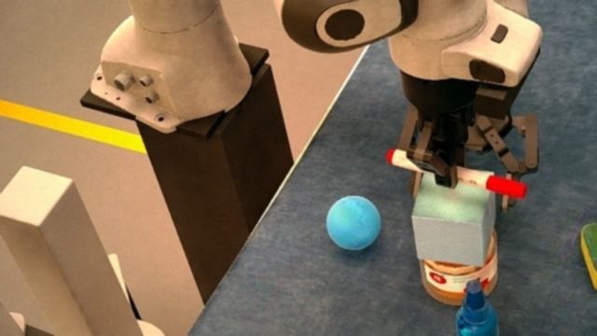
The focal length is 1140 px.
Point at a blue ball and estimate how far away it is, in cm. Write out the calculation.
Pixel: (350, 220)
Edges: (326, 223), (380, 223)
Apparent size = 380 − 326 = 54 px
Real size ≈ 6.1 cm
Distance from the camera = focal length × real size ÷ apparent size = 1140 × 6.1 ÷ 54 = 128.8 cm
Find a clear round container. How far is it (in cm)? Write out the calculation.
Pixel: (437, 288)
Edges: (423, 284), (497, 274)
Apparent size = √((497 − 423)² + (284 − 274)²) = 75 px
Real size ≈ 8.0 cm
Distance from the camera = focal length × real size ÷ apparent size = 1140 × 8.0 ÷ 75 = 121.6 cm
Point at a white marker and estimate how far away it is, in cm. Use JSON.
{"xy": [479, 182], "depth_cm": 112.2}
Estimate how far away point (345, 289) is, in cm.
127.1
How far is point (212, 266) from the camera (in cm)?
174.4
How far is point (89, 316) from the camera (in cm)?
151.8
